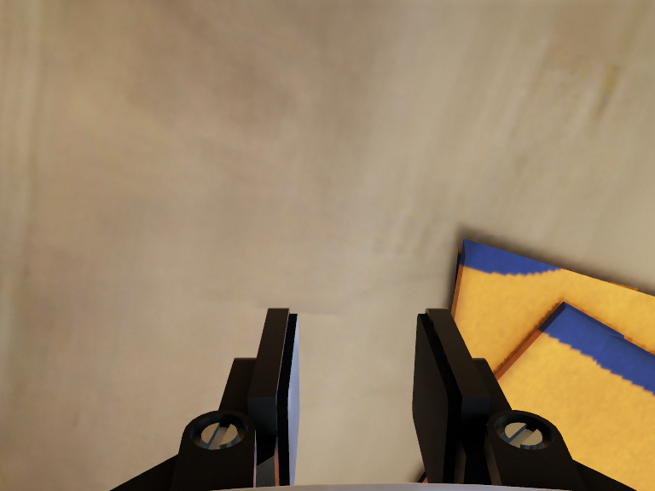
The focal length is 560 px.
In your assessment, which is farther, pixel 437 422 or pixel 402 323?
pixel 402 323

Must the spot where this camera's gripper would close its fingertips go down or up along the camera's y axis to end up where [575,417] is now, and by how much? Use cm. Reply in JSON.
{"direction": "down", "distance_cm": 4.1}

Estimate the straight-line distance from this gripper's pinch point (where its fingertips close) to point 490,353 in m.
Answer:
0.102

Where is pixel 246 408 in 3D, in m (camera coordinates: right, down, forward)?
(-0.016, 0.032, 0.110)

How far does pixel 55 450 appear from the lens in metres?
0.252

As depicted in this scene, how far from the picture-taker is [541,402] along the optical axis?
0.745ft

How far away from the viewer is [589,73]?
0.200 meters

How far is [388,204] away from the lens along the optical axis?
215 mm

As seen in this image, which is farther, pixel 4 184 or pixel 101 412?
pixel 101 412

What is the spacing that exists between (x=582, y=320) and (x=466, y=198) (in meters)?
0.064

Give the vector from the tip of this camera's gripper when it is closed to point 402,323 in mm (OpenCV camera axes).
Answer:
(24, 3, 89)

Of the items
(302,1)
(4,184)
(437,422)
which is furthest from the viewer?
(4,184)

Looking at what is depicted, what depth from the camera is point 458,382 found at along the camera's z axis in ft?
0.341

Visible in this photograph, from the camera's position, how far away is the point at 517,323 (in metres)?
0.221

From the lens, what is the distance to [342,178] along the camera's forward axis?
0.212 metres

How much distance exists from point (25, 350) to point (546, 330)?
8.33 inches

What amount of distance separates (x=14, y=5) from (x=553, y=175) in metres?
0.201

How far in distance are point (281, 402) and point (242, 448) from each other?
0.044 ft

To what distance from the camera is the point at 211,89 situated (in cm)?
20.2

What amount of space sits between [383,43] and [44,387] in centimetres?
19.7

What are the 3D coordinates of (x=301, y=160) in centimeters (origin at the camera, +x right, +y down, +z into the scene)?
(-1.0, -3.2, 21.0)

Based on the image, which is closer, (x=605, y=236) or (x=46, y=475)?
(x=605, y=236)

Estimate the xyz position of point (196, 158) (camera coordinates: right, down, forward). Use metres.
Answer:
(-0.049, -0.032, 0.210)

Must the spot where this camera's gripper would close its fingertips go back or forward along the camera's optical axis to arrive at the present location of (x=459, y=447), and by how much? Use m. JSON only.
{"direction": "back", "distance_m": 0.040}

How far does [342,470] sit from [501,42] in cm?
19.0

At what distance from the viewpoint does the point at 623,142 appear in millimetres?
207

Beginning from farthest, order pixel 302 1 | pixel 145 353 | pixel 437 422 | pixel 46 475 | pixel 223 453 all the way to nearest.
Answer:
1. pixel 46 475
2. pixel 145 353
3. pixel 302 1
4. pixel 437 422
5. pixel 223 453
